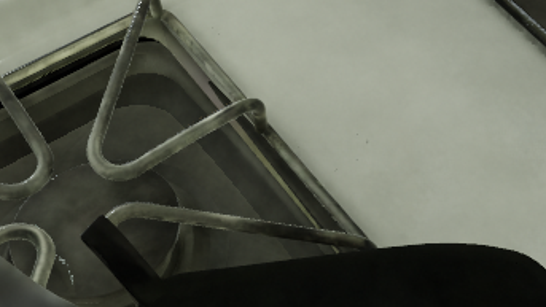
Question: Tell me the distance between pixel (475, 78) and pixel (532, 236). (in cm)
Answer: Just about 10.5 centimeters.

Question: Tell me which of pixel (26, 248) and pixel (475, 78) is more distant from the lens.
Answer: Pixel (475, 78) is the farther one.

Question: What's the depth to pixel (137, 102)? (in cm)
Answer: Its depth is about 54.5 centimeters.

Question: Which is closest to the camera between pixel (239, 147) and pixel (118, 245)?
Answer: Pretty sure it's pixel (118, 245).

Question: What's the camera's distance to pixel (401, 97)? (in cm)
Answer: It's about 52.4 centimeters away.

